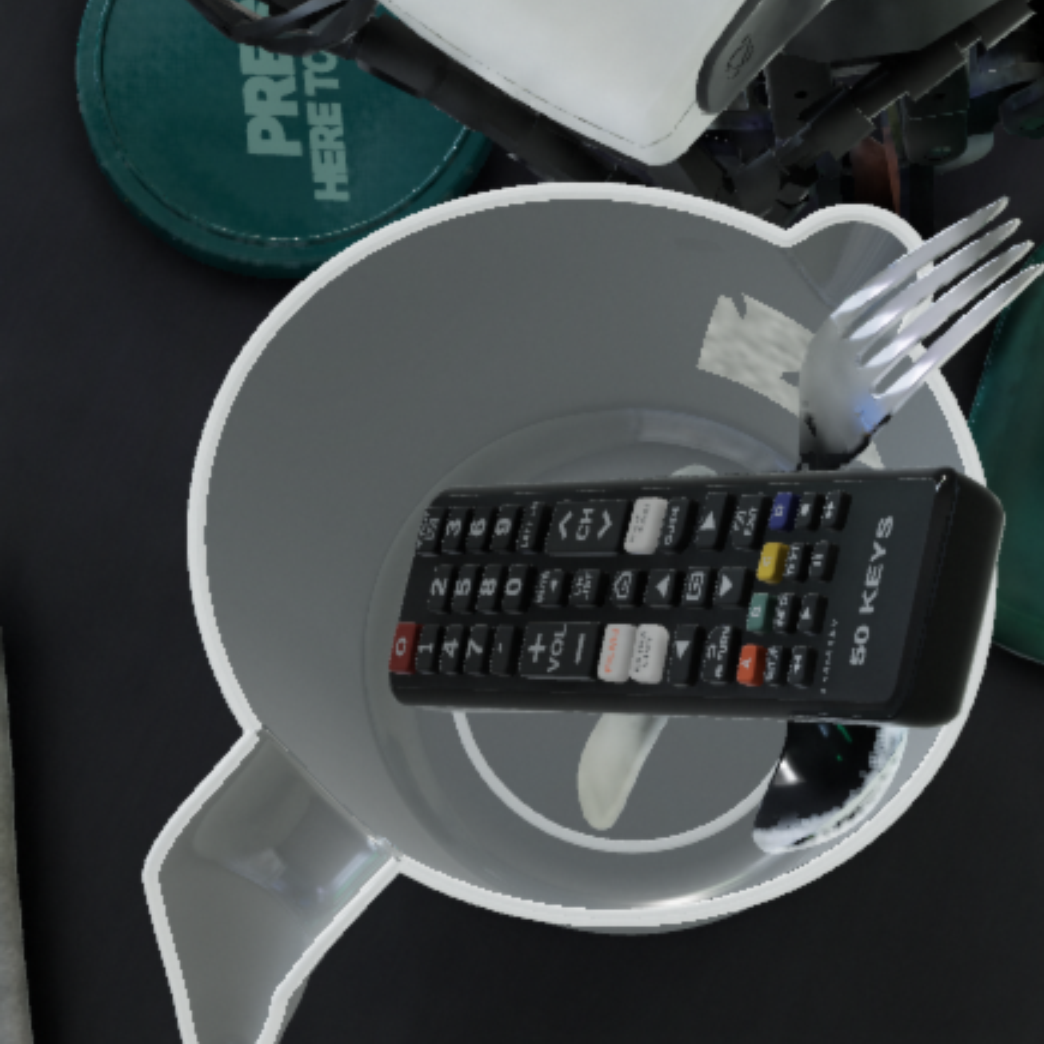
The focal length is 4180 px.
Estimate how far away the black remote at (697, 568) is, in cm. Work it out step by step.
True size ~ 4.4 cm
Opposite edges: (692, 717), (701, 475)
Size in the image = sqrt((701 - 692)**2 + (717 - 475)**2) = 242 px
Depth = focal length * true size / size in the image = 4180 * 4.4 / 242 = 76.0 cm
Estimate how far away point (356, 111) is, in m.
0.841
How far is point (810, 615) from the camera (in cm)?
69.8
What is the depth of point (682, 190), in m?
0.721
